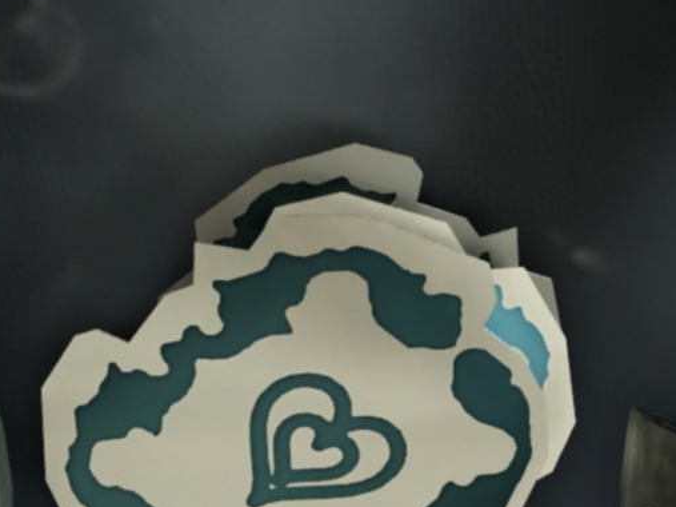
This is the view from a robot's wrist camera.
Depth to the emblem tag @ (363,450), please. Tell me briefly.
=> About 10.4 cm from the camera.
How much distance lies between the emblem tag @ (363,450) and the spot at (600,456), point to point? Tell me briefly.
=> Roughly 3.5 cm in a straight line.
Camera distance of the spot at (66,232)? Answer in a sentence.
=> I'd say 10.2 cm.
